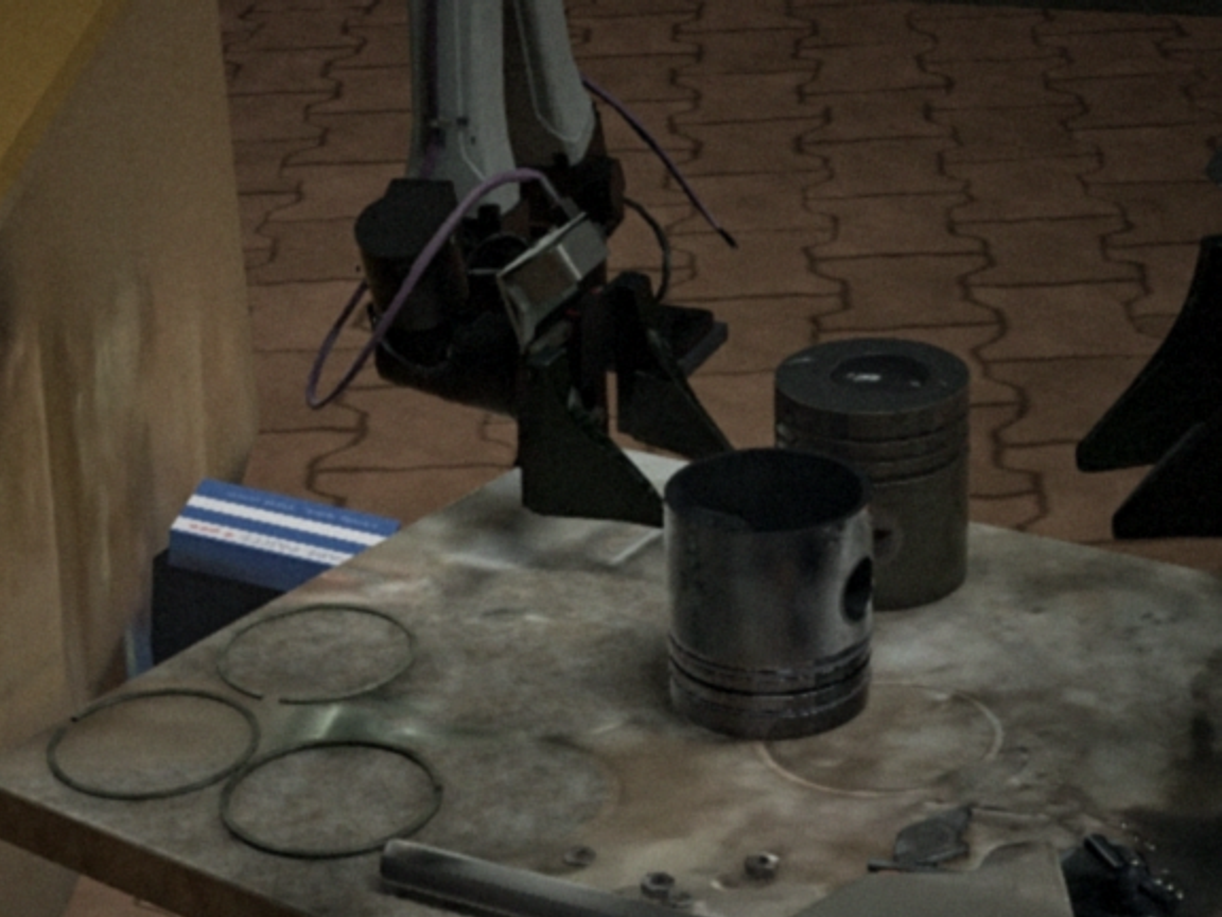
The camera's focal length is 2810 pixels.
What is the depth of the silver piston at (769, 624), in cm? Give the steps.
Actual size: about 15.6 cm
Endpoints: (766, 448), (771, 740)
Size in pixels = sqrt((771 - 766)^2 + (740 - 448)^2) = 292 px
Distance from the camera = focal length * actual size / size in pixels = 2810 * 15.6 / 292 = 150.1 cm
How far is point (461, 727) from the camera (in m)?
1.475
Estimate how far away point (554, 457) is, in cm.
158.6
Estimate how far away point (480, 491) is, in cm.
173.4
